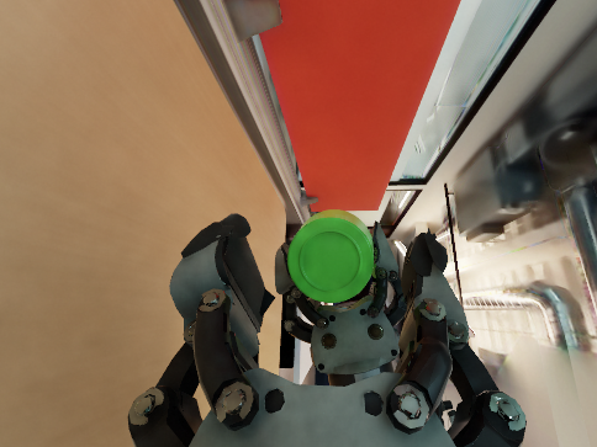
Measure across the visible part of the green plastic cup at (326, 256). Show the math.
Actual span ≈ 5.2 cm
Opposite edges: (287, 256), (373, 256)
Span in pixels = 373 − 287 = 86 px
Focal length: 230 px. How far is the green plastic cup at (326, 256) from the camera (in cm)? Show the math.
Depth = focal length × actual span / span in pixels = 230 × 5.2 / 86 = 13.9 cm
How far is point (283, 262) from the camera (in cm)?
18.8
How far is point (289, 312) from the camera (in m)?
0.206
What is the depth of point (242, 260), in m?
0.100
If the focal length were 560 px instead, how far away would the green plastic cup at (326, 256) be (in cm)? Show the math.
Depth = focal length × actual span / span in pixels = 560 × 5.2 / 86 = 33.9 cm
